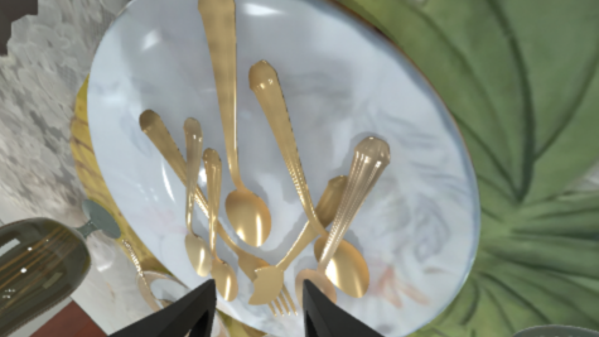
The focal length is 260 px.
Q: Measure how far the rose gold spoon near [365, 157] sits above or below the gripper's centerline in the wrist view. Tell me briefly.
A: I'd say 65mm up.
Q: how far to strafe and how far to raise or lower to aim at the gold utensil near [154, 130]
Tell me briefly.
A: I'd say 73mm to the left and 72mm up.
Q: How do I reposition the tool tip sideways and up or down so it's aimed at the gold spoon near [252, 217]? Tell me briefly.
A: 9mm to the left and 10mm up, then it's aligned.
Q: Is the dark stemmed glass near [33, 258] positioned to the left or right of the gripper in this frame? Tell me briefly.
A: From what I can see, left.
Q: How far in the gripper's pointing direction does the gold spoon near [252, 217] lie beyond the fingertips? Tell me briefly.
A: Still 67mm.
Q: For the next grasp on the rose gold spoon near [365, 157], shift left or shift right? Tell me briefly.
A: Right, no doubt.
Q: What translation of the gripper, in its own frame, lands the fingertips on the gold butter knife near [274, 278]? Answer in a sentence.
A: The gripper should go 7mm to the right, 40mm down and 63mm forward.
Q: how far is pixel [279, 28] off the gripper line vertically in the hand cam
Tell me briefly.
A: Nudge it 117mm up.
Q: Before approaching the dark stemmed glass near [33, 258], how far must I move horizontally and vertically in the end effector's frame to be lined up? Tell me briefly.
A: The gripper should go 203mm to the left and 37mm down.
